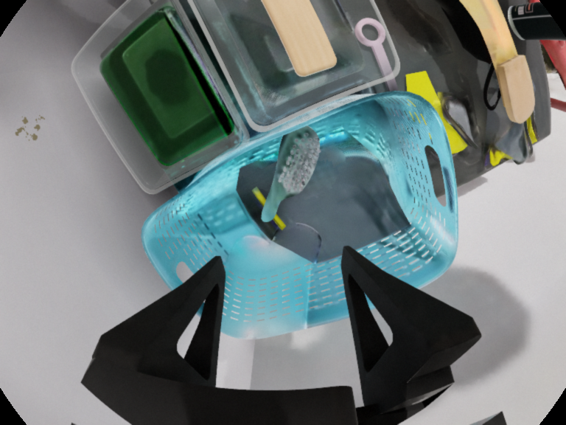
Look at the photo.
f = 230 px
the scrub brush at (294, 150) forward offset from the jaw tips along the approach axis (inches) = 4.6
the scrub brush at (294, 150) lateral offset from the fingertips (inches; count right as positive) = 0.5
lateral correction for the green rectangular container at (157, 71) (inches; use signs: + is right) = -4.7
forward fingertip travel left to the green rectangular container at (157, 71) (inches) = 5.2
the wooden brush at (303, 54) distance from fingertips (inches) = 6.2
sideways alignment to the spot at pixel (312, 47) (inches; count right as positive) = 1.0
claw tip to the spot at pixel (179, 111) distance (inches) = 6.9
fingertip-to-spot at pixel (181, 33) distance (inches) = 8.5
